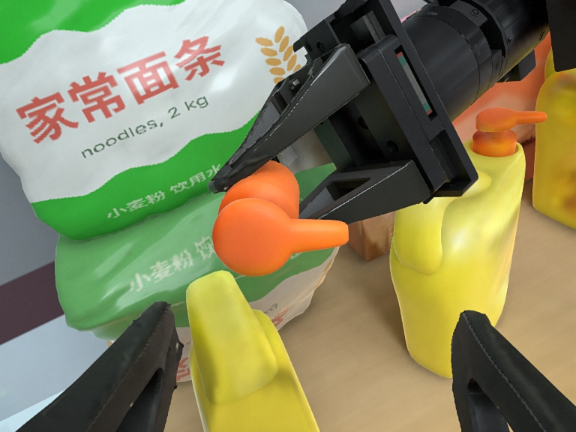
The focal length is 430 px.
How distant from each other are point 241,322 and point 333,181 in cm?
9.5

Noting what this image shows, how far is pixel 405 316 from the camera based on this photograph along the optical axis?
1.245ft

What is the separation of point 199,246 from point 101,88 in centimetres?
14.0

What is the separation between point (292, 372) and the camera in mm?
246

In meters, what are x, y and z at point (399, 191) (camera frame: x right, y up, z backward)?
(0.048, 0.011, -0.185)

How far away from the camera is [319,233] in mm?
153

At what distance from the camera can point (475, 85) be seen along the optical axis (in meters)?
0.21

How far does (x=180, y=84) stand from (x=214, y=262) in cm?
14.2

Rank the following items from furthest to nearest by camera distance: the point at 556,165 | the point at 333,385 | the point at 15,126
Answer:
1. the point at 556,165
2. the point at 333,385
3. the point at 15,126

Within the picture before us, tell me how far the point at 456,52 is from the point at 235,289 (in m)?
0.17

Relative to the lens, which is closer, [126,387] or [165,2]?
[126,387]

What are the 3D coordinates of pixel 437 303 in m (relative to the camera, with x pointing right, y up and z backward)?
(0.113, -0.066, -0.323)

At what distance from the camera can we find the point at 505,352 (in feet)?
0.27

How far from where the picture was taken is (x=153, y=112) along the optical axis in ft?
1.06

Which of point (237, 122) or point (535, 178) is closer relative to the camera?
point (237, 122)

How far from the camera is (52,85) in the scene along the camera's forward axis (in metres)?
0.31

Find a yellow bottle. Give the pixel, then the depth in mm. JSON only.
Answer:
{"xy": [260, 368], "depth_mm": 235}

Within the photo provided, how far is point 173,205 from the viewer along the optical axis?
36.0 cm
